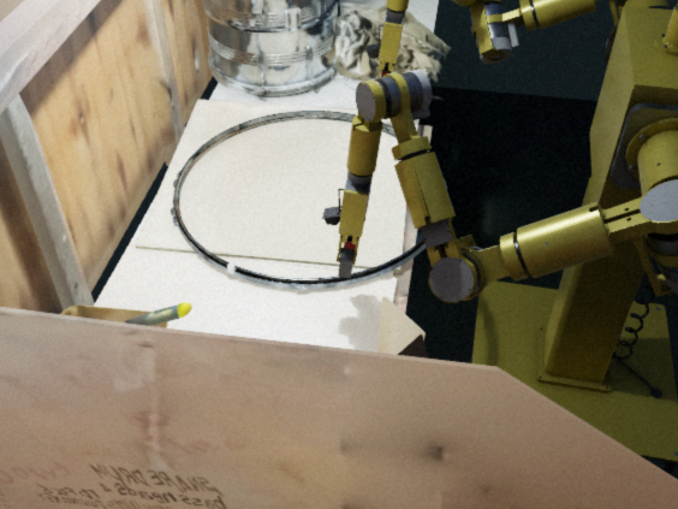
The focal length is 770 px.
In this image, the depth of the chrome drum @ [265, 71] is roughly one hundred ninety-five centimetres.
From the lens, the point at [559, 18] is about one hundred seventy-three centimetres away.
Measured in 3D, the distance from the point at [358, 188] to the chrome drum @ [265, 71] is eighty-one centimetres.
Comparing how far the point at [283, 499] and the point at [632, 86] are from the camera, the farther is the point at [632, 86].
